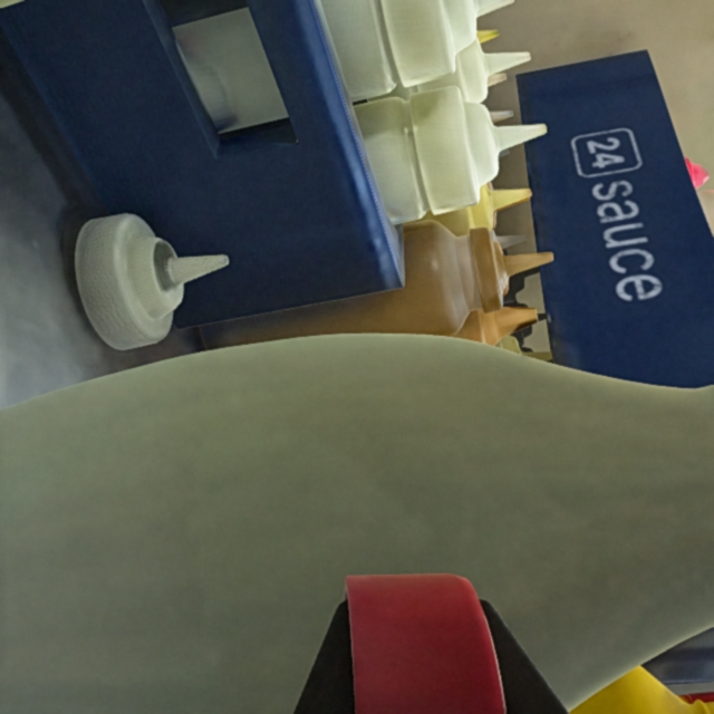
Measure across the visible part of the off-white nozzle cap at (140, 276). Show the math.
Real span ≈ 4.8 cm
Endpoints: (109, 345), (158, 237)
Span in pixels = √((158 − 109)² + (345 − 237)²) = 119 px
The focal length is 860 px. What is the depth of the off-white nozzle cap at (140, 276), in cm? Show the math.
Distance = focal length × real span ÷ span in pixels = 860 × 4.8 ÷ 119 = 34.7 cm
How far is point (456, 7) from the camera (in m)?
0.33
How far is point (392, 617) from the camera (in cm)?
8.4
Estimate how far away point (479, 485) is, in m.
0.16
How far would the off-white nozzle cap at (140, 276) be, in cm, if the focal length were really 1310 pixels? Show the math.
Distance = focal length × real span ÷ span in pixels = 1310 × 4.8 ÷ 119 = 52.8 cm
